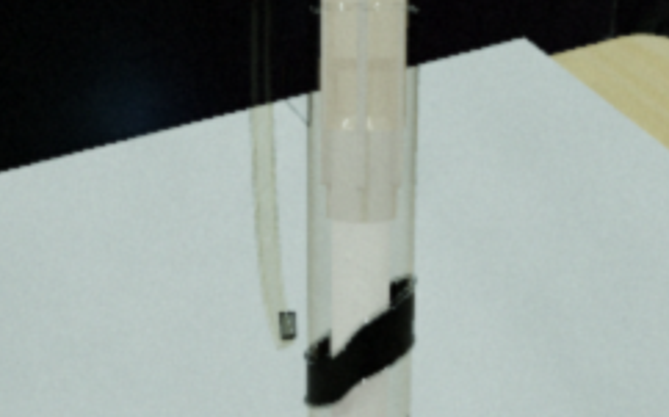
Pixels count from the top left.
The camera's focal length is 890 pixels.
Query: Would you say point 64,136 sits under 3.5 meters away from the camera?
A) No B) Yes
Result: B
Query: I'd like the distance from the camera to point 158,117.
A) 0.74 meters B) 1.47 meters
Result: B
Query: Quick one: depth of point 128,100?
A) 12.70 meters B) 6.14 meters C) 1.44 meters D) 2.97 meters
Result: C
